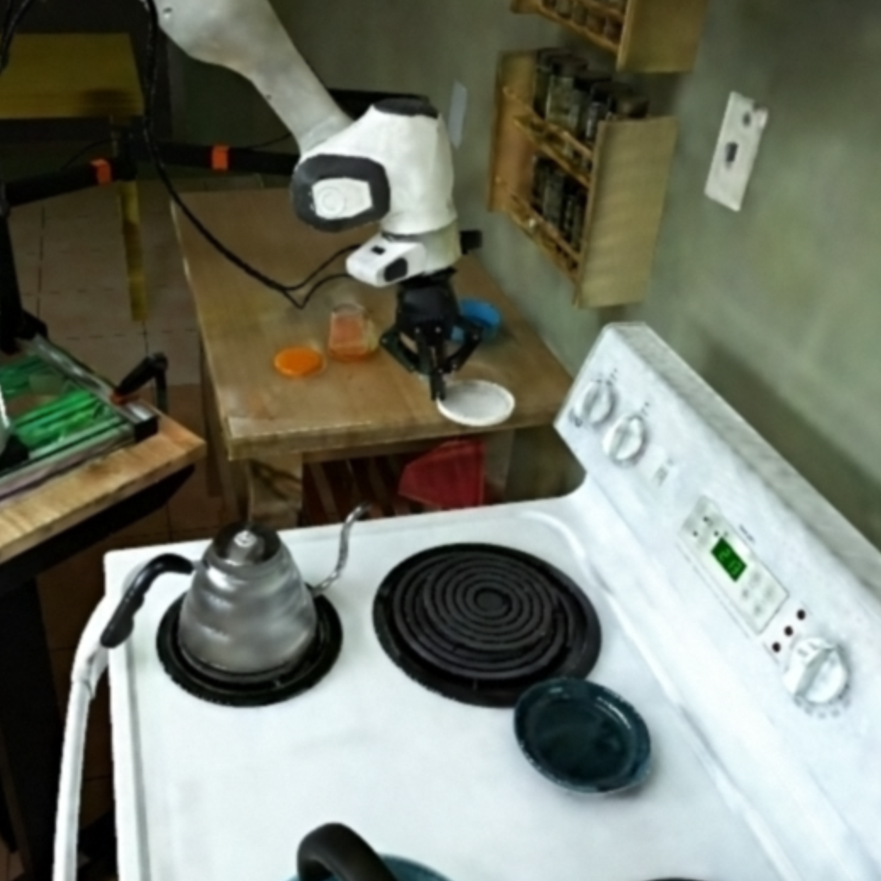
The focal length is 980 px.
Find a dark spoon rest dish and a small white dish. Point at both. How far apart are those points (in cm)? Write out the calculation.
Dark spoon rest dish: pixel (584, 725), depth ≈ 93.1 cm
Small white dish: pixel (479, 409), depth ≈ 120.5 cm
Difference in the image plane ≈ 31.9 cm
Depth difference = 120.5 - 93.1 = 27.4 cm
Distance = √(difference in the image plane² + depth difference²) = √(31.9² + 27.4²) = 42.1 cm
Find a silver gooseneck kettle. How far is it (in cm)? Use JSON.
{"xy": [270, 600], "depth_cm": 93.9}
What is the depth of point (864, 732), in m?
0.72
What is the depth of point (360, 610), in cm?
105.2
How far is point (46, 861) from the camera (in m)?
1.59
